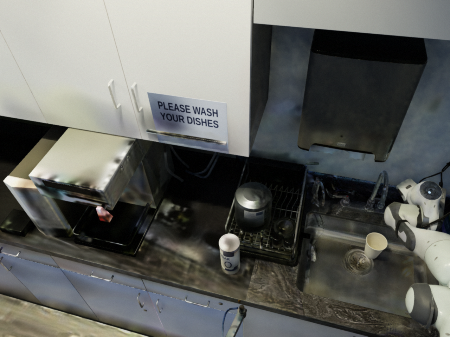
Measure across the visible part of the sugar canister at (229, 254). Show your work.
Real size ≈ 7.3 cm
Opposite edges: (220, 254), (239, 254)
Size in the image = 239 − 220 = 19 px
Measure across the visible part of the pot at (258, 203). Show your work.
Real size ≈ 14.5 cm
Opposite edges: (234, 207), (271, 207)
Size in the image = 271 − 234 = 37 px
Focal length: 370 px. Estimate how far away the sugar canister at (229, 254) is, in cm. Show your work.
Depth = focal length × real size / size in the image = 370 × 7.3 / 19 = 142.2 cm
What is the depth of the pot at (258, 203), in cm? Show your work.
Depth = focal length × real size / size in the image = 370 × 14.5 / 37 = 145.0 cm
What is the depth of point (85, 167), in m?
1.248
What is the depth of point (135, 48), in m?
1.045
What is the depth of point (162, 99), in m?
1.156
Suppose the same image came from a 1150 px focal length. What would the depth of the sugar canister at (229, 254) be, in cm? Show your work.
Depth = focal length × real size / size in the image = 1150 × 7.3 / 19 = 441.8 cm
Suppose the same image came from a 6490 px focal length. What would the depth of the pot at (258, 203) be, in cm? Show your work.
Depth = focal length × real size / size in the image = 6490 × 14.5 / 37 = 2543.4 cm
